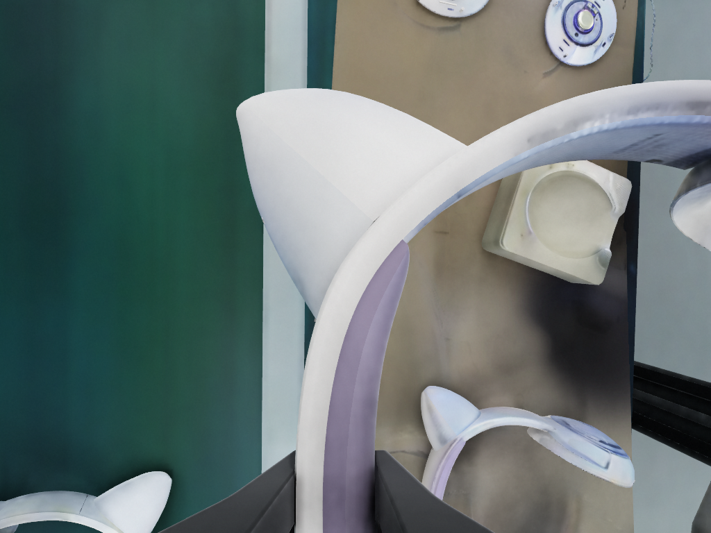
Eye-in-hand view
Estimate the distance from the camera to the spot at pixel column 367, row 500.
Roughly 0.078m from the viewpoint.

Find the distance between the off-white block at column 578, row 224 and the camera.
0.395m, roughly.

From the camera's point of view, which is nearer: the white headphones at column 341, row 167 or the spot at pixel column 544, row 48?
Looks like the white headphones at column 341, row 167.

